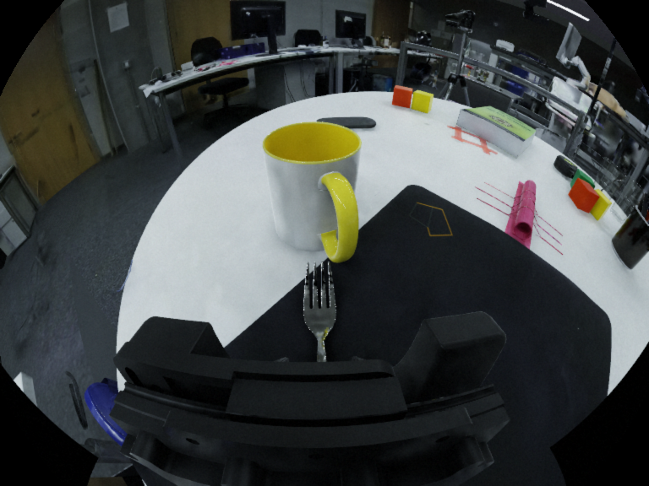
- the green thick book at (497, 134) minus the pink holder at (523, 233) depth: 181 mm
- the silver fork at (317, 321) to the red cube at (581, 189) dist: 578 mm
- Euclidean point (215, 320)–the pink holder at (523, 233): 371 mm
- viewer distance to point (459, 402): 36 mm
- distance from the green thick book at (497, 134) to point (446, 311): 495 mm
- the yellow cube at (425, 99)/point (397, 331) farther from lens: the yellow cube at (425, 99)
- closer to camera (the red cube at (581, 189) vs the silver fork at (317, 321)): the silver fork
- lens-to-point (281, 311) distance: 190 mm
